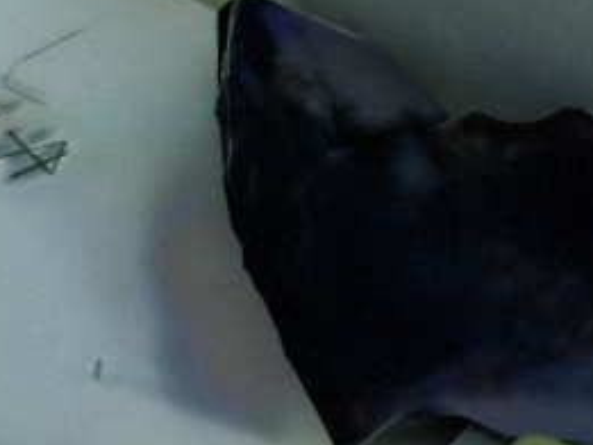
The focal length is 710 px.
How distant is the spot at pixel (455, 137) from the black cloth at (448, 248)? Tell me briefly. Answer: Roughly 3.0 centimetres in a straight line.
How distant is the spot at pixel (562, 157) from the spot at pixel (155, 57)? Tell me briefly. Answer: Roughly 21.2 centimetres in a straight line.
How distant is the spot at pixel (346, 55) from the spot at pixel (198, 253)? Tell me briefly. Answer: Roughly 8.8 centimetres in a straight line.
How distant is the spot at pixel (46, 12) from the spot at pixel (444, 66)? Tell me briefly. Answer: Roughly 23.7 centimetres in a straight line.
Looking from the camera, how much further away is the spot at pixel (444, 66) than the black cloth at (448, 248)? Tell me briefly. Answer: Around 4.8 centimetres deeper.
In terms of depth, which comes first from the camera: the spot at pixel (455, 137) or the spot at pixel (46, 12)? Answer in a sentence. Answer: I'd say the spot at pixel (455, 137).
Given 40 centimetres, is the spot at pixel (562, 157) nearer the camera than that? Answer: Yes
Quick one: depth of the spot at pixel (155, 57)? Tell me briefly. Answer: Close to 32.2 centimetres.
